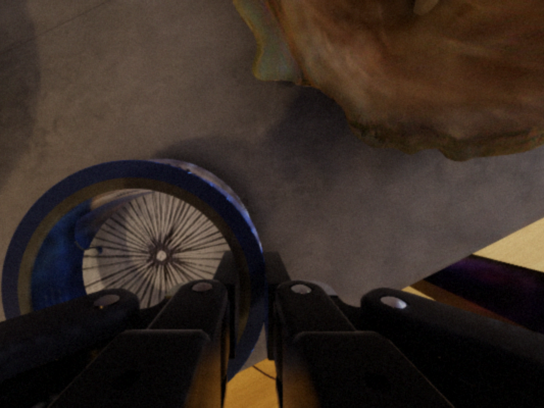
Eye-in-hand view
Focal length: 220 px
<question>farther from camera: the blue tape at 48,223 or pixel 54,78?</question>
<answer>pixel 54,78</answer>
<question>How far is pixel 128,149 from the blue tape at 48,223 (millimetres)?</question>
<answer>60 mm</answer>
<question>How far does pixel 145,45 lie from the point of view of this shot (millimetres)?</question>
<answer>114 mm</answer>
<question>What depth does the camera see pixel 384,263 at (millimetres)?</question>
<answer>137 mm</answer>
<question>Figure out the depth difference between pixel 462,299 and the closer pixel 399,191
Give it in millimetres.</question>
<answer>241 mm</answer>
